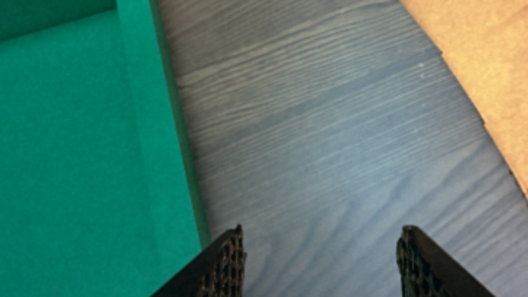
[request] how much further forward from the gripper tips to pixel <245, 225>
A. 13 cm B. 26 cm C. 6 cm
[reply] A.
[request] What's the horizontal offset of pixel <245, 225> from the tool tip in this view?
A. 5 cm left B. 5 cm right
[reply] A.
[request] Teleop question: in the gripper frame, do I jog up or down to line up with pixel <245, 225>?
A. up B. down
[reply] B.
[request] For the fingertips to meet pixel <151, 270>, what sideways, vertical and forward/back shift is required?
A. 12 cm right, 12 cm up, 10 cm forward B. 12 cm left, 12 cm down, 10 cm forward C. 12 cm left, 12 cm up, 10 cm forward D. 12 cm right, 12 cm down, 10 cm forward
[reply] B.
